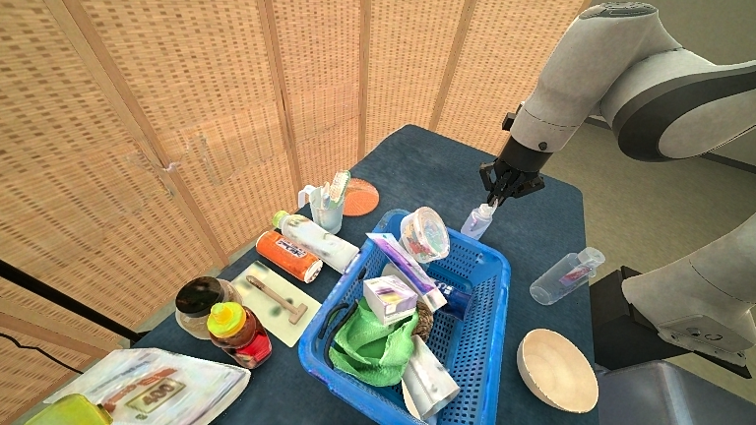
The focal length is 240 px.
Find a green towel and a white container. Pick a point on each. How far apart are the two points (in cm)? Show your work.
Green towel: at (387, 354), depth ≈ 33.6 cm
White container: at (429, 376), depth ≈ 34.4 cm
Gap across the image ≈ 7.1 cm
Depth gap = 34.4 − 33.6 = 0.8 cm
Straight-line distance = √(gap across the image² + depth gap²) = √(7.1² + 0.8²) = 7.1 cm
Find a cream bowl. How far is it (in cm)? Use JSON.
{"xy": [561, 386], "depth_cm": 42.0}
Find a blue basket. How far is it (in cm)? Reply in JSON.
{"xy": [492, 264], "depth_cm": 49.3}
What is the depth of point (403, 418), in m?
0.292
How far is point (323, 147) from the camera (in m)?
1.389
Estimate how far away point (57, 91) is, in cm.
55.9
